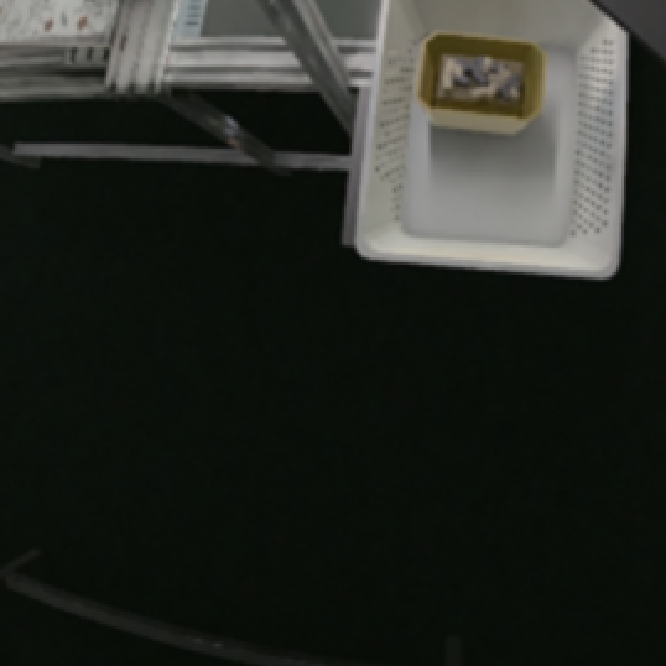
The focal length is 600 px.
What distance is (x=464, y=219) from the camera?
0.623 meters

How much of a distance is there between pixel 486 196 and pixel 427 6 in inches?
8.66

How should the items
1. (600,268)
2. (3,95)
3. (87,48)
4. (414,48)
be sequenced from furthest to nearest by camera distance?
(3,95) → (87,48) → (414,48) → (600,268)

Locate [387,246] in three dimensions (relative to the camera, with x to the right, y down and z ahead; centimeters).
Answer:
(5.2, -8.4, 57.4)

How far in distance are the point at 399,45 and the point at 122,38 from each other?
0.386m

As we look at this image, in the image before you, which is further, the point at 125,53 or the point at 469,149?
the point at 125,53

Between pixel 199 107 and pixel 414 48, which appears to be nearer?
pixel 414 48

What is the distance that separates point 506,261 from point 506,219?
0.099m

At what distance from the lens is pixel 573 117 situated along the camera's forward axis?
0.589m

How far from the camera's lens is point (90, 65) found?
0.750m

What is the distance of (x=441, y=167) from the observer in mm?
623

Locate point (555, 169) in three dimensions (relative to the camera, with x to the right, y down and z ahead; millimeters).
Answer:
(240, -177, 599)

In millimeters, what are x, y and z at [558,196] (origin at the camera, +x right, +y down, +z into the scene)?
(242, -146, 601)

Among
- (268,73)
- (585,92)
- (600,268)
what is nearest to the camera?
(600,268)

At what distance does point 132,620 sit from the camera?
56.22 inches

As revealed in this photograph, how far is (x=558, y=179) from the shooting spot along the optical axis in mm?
599

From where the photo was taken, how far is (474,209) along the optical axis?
620mm

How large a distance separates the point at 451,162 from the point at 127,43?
45.3cm

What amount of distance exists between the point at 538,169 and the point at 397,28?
0.710 ft

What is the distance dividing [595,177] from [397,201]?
21.0 centimetres

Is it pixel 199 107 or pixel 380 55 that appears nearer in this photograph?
pixel 380 55

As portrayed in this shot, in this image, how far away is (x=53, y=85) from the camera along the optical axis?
771 mm

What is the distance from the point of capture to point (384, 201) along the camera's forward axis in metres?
0.590
